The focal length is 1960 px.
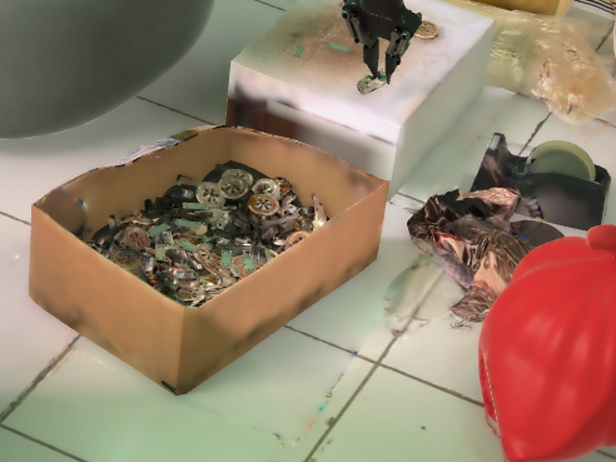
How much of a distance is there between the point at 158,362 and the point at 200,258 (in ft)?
0.669

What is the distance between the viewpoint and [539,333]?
2.055m

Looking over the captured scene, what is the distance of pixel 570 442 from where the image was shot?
6.685 feet

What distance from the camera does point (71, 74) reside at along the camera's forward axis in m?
2.323

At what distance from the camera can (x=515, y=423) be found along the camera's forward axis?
205.7cm

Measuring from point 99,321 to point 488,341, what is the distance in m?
0.422

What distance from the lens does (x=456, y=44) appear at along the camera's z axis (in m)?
2.510

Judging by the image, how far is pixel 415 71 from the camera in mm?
2448

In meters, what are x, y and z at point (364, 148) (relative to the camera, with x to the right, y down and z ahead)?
(0.069, -0.101, 2.391)

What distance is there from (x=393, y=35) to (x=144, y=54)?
32.9cm

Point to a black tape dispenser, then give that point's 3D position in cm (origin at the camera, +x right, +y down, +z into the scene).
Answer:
(564, 198), at (31.3, -4.0, 239.6)

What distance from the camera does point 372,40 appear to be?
232.5 centimetres

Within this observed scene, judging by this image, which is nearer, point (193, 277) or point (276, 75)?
point (193, 277)

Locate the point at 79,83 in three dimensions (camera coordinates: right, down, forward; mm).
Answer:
(-272, -176, 2337)

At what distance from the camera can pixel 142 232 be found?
2.263 meters

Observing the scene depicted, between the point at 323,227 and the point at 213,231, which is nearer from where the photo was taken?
the point at 323,227

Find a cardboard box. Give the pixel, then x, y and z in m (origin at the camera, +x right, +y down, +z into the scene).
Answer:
(73,207), at (-0.265, -0.027, 2.218)

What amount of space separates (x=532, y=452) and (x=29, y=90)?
736mm
